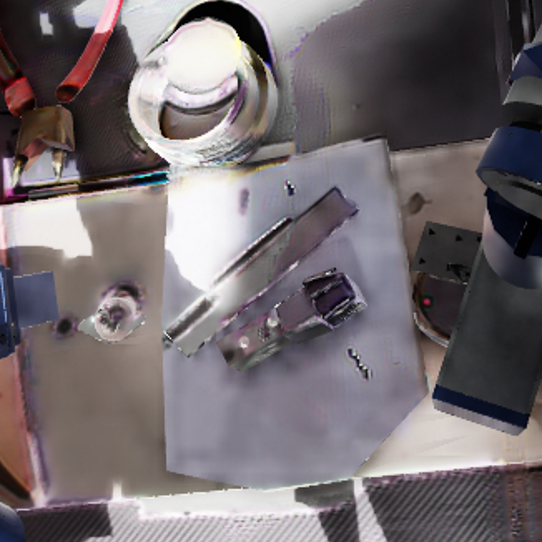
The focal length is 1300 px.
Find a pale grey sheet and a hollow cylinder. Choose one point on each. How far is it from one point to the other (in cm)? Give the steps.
Pale grey sheet: pixel (325, 409), depth ≈ 79.9 cm
Hollow cylinder: pixel (261, 118), depth ≈ 87.7 cm
Offset in the image plane ≈ 18.6 cm
Depth offset = 87.7 - 79.9 = 7.8 cm
Distance = sqrt(offset in the image plane^2 + depth offset^2) = sqrt(18.6^2 + 7.8^2) = 20.2 cm
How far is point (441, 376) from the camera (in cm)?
57.5
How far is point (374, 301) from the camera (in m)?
0.816
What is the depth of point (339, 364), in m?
0.807
